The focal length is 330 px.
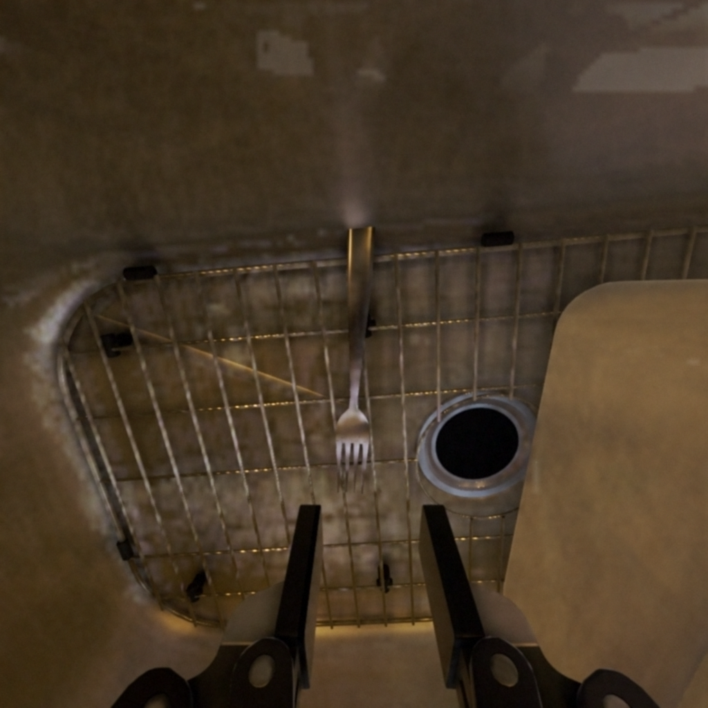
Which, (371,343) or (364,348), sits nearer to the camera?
(364,348)

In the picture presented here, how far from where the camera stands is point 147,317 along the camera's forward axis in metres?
0.25

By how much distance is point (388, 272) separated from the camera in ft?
0.79

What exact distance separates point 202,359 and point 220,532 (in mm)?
180

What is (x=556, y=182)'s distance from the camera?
0.467 ft

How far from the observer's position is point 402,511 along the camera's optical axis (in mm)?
317

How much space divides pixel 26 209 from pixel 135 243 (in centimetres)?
9.7

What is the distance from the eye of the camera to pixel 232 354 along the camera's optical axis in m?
0.27

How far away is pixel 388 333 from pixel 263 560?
9.31 inches

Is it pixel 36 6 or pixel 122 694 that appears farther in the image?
pixel 122 694

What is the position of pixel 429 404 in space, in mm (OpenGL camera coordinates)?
(66, -44, -284)

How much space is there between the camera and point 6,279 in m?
0.20

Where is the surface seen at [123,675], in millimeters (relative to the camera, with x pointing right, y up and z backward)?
(-204, -285, -290)

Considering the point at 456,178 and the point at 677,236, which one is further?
the point at 677,236

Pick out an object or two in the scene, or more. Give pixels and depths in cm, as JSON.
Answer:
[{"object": "steel fork", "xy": [359, 289], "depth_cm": 21.8}, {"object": "wire grid", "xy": [113, 342], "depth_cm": 24.1}]

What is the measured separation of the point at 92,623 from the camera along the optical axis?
28.5 centimetres

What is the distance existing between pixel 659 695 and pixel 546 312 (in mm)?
191

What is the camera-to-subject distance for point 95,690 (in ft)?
0.89
